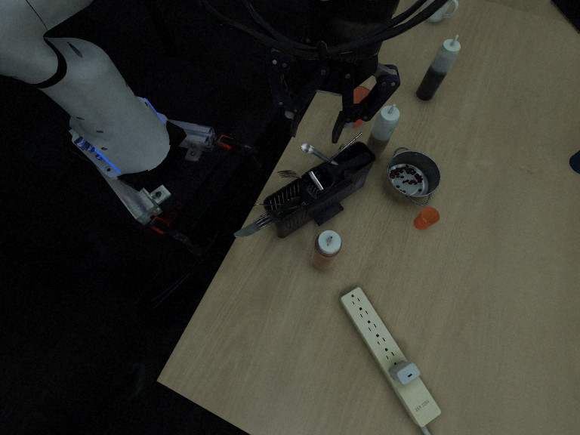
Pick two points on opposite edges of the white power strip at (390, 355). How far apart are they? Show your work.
Physical size ≈ 5.1 cm
Edge pixels: (377, 364), (400, 350)
Size in pixels = √((400 − 377)² + (364 − 350)²) = 27 px
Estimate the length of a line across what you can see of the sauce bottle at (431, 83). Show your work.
Physical size ≈ 13.4 cm
Edge pixels: (423, 100), (446, 55)
Size in pixels = √((446 − 423)² + (100 − 55)²) = 51 px
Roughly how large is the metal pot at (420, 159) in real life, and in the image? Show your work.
Physical size ≈ 12.8 cm
Edge pixels: (387, 167), (437, 187)
Size in pixels = √((437 − 387)² + (187 − 167)²) = 54 px
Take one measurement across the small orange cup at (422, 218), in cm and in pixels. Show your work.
Physical size ≈ 5.8 cm
Edge pixels: (413, 224), (437, 211)
Size in pixels = √((437 − 413)² + (224 − 211)²) = 27 px
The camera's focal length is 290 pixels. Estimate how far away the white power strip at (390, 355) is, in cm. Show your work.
Depth = focal length × physical size / size in pixels = 290 × 5.1 / 27 = 54.8 cm
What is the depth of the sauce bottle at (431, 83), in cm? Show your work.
Depth = focal length × physical size / size in pixels = 290 × 13.4 / 51 = 76.2 cm
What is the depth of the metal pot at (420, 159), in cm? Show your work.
Depth = focal length × physical size / size in pixels = 290 × 12.8 / 54 = 68.7 cm
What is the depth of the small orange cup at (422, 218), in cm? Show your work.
Depth = focal length × physical size / size in pixels = 290 × 5.8 / 27 = 62.3 cm
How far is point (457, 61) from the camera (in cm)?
86.8
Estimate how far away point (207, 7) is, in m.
0.17
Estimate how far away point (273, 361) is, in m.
0.58
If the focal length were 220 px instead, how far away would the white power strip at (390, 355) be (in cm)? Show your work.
Depth = focal length × physical size / size in pixels = 220 × 5.1 / 27 = 41.6 cm
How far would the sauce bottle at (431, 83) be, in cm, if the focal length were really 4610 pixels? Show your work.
Depth = focal length × physical size / size in pixels = 4610 × 13.4 / 51 = 1211.3 cm
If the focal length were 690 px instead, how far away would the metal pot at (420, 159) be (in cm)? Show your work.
Depth = focal length × physical size / size in pixels = 690 × 12.8 / 54 = 163.6 cm
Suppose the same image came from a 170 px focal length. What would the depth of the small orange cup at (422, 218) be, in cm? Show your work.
Depth = focal length × physical size / size in pixels = 170 × 5.8 / 27 = 36.5 cm
